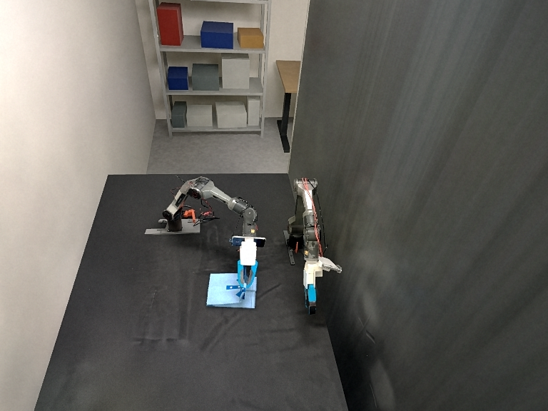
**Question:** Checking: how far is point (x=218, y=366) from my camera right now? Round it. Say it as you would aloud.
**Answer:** One hundred thirty-one centimetres

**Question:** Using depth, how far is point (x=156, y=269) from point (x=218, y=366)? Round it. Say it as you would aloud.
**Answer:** Fifty-six centimetres

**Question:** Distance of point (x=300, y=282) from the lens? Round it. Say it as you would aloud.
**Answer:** One hundred sixty-two centimetres

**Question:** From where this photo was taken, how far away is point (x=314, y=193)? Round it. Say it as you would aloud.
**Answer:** One hundred forty-five centimetres

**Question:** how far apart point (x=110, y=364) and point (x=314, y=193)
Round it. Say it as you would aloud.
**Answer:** One hundred four centimetres

